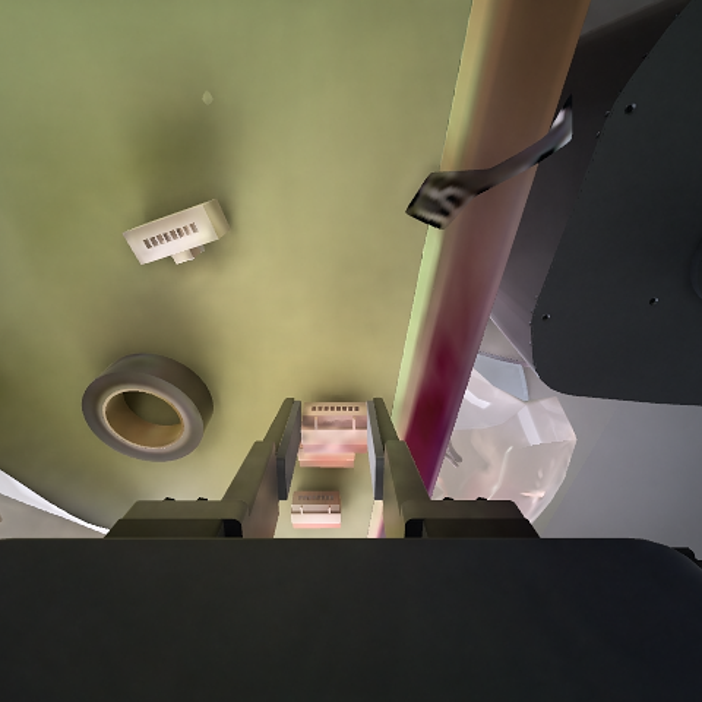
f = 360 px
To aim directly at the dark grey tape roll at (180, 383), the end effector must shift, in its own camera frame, up.
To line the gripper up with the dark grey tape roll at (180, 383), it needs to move 7.4 cm to the left.
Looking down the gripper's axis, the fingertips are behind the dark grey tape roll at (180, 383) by 0.8 cm.
